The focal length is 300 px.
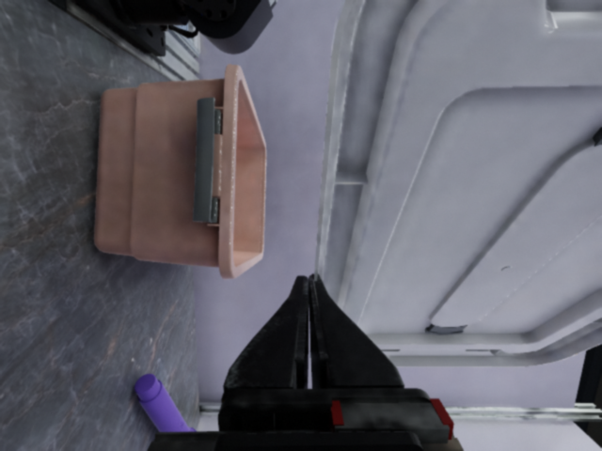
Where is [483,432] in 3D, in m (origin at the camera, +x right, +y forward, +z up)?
(0.445, 0.719, -0.504)

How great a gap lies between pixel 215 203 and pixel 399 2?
0.736 feet

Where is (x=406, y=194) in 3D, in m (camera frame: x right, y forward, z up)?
(0.040, 0.112, 0.012)

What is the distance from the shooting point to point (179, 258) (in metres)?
0.289

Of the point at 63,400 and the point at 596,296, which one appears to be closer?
the point at 596,296

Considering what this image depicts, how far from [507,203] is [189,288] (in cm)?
56.4

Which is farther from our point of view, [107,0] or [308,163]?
[308,163]

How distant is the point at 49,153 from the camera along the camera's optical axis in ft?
0.803

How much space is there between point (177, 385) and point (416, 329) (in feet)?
1.561

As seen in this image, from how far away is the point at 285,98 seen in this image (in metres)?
0.618

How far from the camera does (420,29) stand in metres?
0.071

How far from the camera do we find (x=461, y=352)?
265 mm

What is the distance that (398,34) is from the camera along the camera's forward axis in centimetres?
7.9

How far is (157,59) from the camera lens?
43.9cm

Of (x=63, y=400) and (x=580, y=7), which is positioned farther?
(x=63, y=400)

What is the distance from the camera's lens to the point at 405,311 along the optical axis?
8.49 inches

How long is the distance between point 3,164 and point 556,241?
34.4 cm
